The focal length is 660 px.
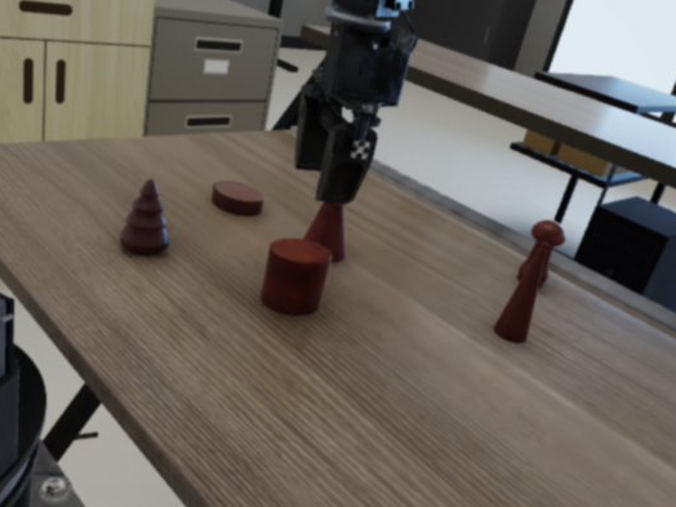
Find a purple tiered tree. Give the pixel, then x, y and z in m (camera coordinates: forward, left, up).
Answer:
(145, 239), at (0.454, 0.133, 0.010)

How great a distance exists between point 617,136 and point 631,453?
29.4cm

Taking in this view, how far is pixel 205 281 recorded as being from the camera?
448 millimetres

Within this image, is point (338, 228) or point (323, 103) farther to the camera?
point (338, 228)

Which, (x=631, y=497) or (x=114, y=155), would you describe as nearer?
(x=631, y=497)

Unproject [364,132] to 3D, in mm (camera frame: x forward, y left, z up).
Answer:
(381, -15, 71)

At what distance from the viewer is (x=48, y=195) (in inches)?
20.22

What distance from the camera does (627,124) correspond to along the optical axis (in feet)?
2.070

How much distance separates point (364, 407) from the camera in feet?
1.196

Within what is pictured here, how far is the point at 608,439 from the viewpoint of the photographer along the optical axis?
386 millimetres

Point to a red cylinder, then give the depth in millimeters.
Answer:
(310,263), 417 millimeters

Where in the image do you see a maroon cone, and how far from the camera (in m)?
(517, 306), 0.457 m

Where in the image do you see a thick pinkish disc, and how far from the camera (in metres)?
(252, 201), 0.554 metres

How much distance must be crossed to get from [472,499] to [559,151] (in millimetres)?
1777

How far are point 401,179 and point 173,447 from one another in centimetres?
47.2

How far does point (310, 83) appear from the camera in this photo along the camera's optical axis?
0.825m

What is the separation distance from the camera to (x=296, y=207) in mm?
601

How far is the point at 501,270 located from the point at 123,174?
0.343 m

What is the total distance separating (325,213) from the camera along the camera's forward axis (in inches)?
19.93

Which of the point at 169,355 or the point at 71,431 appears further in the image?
the point at 71,431

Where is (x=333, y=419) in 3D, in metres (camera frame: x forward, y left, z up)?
(0.349, 0.002, -0.089)
